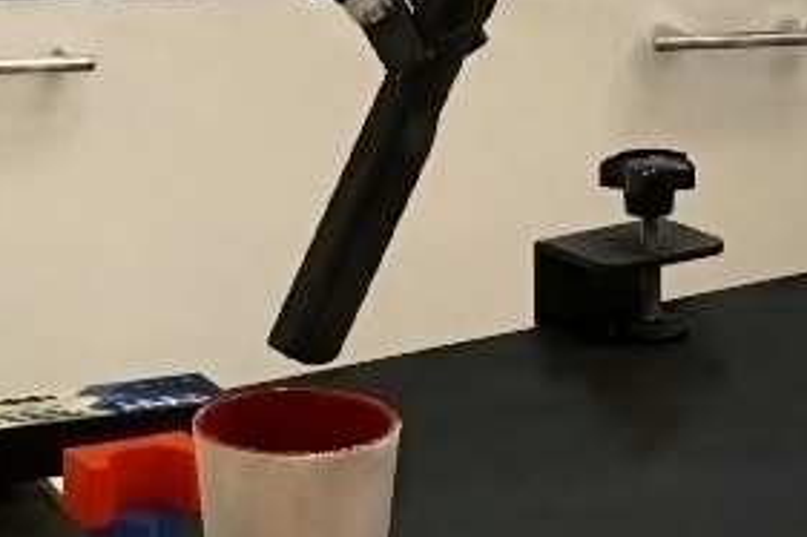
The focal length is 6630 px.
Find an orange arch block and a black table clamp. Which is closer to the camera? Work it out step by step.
Orange arch block: pixel (107, 475), depth ≈ 296.0 cm
Black table clamp: pixel (621, 279), depth ≈ 338.7 cm
Depths: 296.0 < 338.7
Answer: orange arch block
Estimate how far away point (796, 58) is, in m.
4.570
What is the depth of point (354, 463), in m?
2.851
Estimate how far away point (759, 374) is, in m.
3.285
